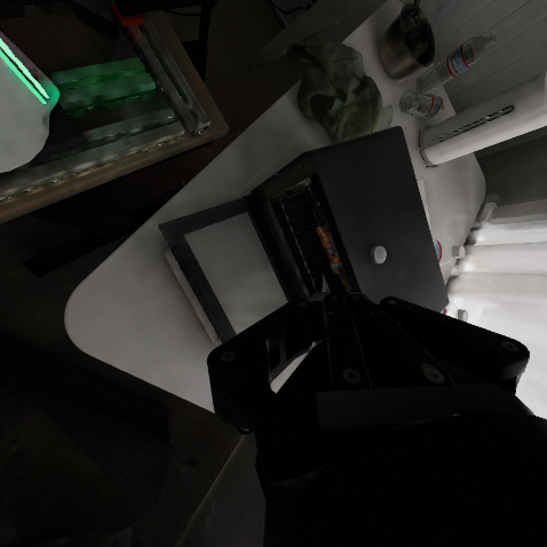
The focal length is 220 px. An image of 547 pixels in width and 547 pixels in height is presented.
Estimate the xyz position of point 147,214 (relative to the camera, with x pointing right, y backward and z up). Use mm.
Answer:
(-491, -961, 258)

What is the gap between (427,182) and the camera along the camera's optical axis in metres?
0.655

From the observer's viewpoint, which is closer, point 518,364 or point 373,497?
point 373,497

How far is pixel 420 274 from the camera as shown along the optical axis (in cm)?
36.1

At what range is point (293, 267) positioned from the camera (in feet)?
1.467

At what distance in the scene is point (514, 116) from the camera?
1.365 feet

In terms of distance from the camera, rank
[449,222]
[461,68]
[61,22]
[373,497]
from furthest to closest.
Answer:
[449,222] > [461,68] > [61,22] > [373,497]

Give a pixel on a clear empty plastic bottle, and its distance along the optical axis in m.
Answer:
(421, 106), 0.561 m

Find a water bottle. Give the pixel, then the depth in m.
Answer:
(460,61), 0.486 m

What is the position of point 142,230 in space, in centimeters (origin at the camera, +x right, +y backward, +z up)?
(-20.6, -39.2, 7.8)

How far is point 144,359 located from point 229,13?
165.2 centimetres

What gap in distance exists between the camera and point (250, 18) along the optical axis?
111.0 centimetres

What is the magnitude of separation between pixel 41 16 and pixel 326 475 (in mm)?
588

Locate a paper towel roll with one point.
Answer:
[545, 93]

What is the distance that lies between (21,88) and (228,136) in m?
1.032

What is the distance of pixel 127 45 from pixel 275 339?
0.485 meters

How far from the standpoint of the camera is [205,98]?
404 millimetres

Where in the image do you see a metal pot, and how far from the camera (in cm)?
(401, 66), 51.2 cm

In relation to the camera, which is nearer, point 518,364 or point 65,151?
point 518,364

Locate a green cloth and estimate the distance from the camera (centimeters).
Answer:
[334, 76], 45.9 centimeters

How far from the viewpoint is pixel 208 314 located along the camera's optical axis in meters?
0.382

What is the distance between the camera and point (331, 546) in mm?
33
